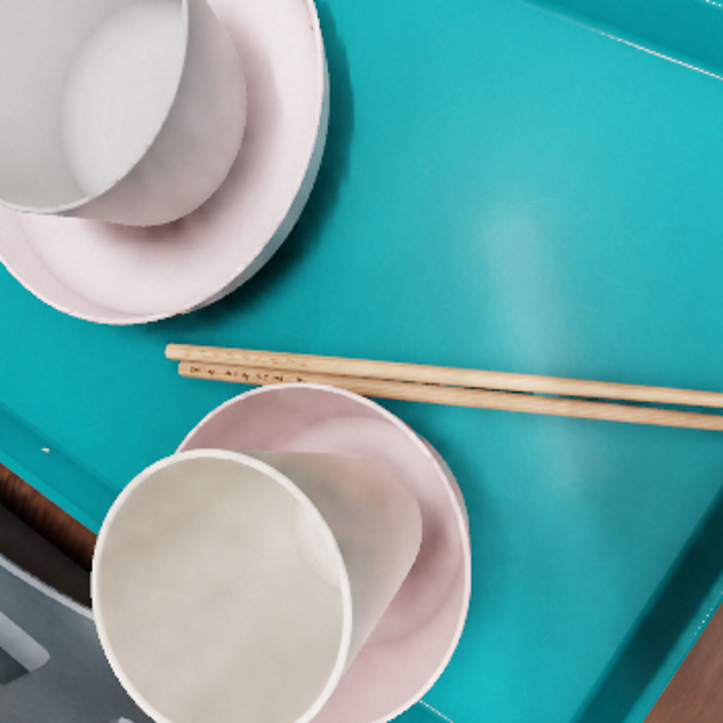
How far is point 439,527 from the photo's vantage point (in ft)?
0.608

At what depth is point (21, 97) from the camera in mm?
268

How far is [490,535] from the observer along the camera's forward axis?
0.178 meters

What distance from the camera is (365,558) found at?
0.123 metres

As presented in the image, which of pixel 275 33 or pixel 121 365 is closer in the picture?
pixel 275 33

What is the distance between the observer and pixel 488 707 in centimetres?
17.1

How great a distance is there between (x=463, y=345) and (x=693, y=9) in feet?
0.458

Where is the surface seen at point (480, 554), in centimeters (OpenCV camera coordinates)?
(5.2, 8.1, 18.0)

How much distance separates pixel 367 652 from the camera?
0.602ft

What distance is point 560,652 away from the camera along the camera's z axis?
16.1 cm

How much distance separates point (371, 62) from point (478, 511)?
19.3 centimetres

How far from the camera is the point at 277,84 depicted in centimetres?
23.8

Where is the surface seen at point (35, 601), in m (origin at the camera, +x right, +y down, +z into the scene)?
(-0.127, 0.105, 0.229)

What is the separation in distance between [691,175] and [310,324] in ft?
0.535

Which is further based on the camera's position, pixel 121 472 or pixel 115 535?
pixel 121 472

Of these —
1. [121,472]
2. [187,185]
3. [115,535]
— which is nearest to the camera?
[115,535]

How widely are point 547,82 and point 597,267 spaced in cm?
7.5
